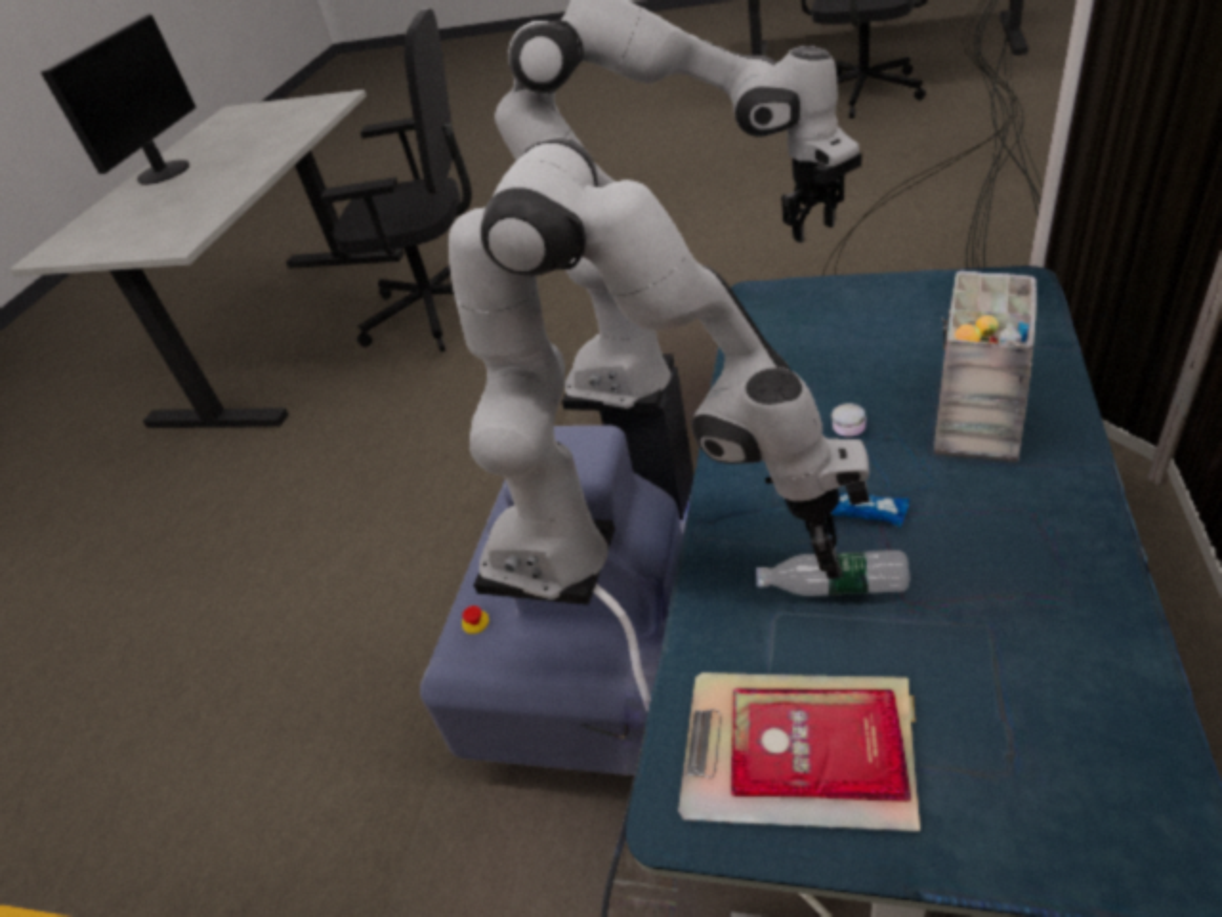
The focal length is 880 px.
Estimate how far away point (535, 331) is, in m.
1.184
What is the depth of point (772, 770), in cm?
116.6
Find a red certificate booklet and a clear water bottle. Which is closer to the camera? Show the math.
Red certificate booklet: pixel (793, 721), depth ≈ 121.4 cm
Clear water bottle: pixel (791, 572), depth ≈ 135.2 cm
Compare the depths: 121.4 < 135.2
Answer: red certificate booklet
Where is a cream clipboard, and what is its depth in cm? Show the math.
Pixel: (701, 788)
Opposite edges: (685, 749), (912, 754)
Span in pixels = √((912 − 685)² + (754 − 749)²) = 227 px
True span ≈ 29.6 cm
Distance = focal length × true span ÷ span in pixels = 880 × 29.6 ÷ 227 = 114.7 cm
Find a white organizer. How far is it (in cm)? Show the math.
Pixel: (980, 379)
Opposite edges: (976, 458), (997, 273)
Span in pixels = √((997 − 976)² + (458 − 273)²) = 186 px
True span ≈ 31.9 cm
Distance = focal length × true span ÷ span in pixels = 880 × 31.9 ÷ 186 = 150.9 cm
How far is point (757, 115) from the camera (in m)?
1.527
